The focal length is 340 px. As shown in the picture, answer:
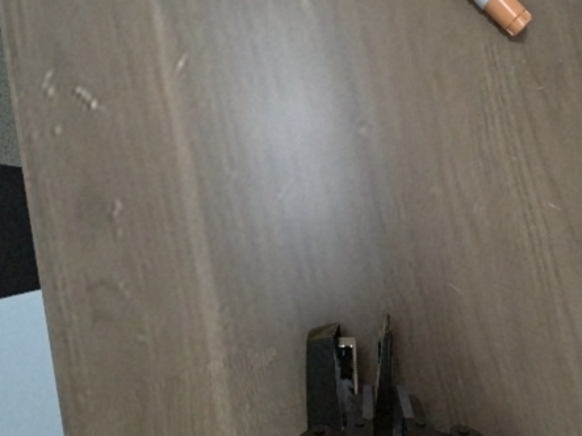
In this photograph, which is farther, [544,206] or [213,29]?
[213,29]

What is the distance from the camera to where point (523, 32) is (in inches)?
8.06

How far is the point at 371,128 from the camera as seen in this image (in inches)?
9.02

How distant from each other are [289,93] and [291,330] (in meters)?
0.165

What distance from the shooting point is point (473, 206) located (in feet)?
0.702

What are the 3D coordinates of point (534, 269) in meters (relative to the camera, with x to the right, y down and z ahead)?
(0.168, 0.036, 0.205)

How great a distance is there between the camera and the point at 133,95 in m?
0.266

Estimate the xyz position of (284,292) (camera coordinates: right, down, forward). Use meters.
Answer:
(0.000, 0.051, 0.244)

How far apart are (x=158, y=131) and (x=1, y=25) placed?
13.6 centimetres

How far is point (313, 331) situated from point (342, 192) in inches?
3.65

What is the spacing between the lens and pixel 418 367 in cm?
22.4

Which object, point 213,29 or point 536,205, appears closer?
point 536,205

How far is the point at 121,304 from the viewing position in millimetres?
269

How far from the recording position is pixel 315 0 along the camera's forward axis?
237 mm

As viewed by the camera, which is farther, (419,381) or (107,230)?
(107,230)

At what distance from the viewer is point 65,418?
278mm

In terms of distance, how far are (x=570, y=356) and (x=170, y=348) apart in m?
0.275

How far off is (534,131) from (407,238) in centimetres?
11.5

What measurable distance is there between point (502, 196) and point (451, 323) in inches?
3.73

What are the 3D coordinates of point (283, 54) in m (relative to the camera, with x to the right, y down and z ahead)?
(-0.002, -0.116, 0.242)

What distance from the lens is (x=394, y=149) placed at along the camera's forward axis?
226mm
